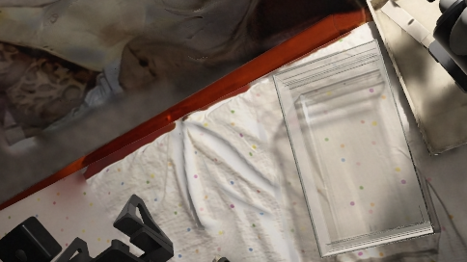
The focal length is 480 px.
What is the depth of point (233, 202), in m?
0.714
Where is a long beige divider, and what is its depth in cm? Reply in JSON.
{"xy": [419, 33], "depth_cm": 63.2}
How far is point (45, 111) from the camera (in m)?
1.233
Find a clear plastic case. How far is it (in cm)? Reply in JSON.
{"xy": [322, 116], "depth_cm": 59.9}
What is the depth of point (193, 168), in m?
0.730
